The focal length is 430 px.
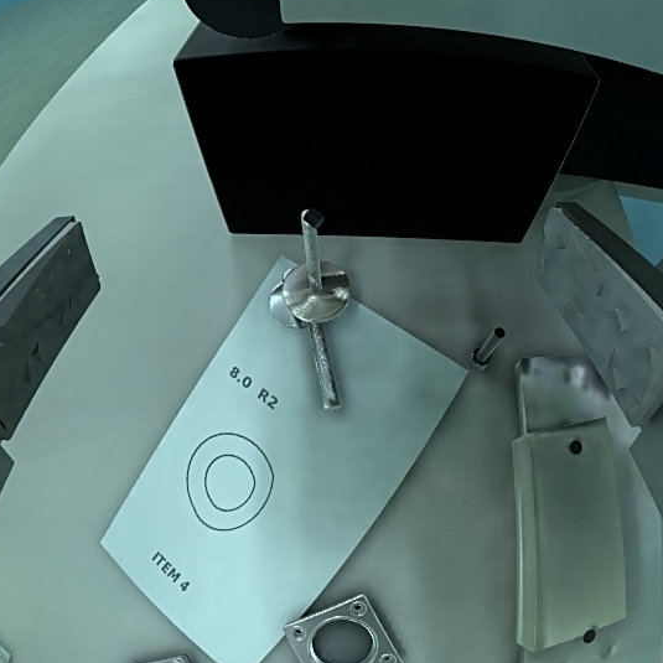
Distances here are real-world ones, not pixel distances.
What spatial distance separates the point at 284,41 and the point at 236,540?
237 millimetres

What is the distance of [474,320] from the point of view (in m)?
0.247

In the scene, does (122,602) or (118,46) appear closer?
(122,602)

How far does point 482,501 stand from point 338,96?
212mm

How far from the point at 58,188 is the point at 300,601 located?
14.03 inches

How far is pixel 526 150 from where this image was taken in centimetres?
19.3

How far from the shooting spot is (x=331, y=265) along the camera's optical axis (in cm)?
22.1

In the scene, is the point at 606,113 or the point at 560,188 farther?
the point at 560,188

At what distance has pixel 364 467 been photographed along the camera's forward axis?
8.24 inches

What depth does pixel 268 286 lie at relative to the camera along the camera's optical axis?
255mm

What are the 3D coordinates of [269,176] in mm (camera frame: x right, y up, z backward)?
(-35, 85, -224)

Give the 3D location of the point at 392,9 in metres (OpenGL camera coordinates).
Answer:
(0.010, 0.053, -0.056)

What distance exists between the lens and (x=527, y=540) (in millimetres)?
172

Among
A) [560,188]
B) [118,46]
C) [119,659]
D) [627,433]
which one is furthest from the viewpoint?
[118,46]

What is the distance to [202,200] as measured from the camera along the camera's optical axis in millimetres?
290

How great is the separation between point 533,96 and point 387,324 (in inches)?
5.73

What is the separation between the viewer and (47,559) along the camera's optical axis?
0.607 feet
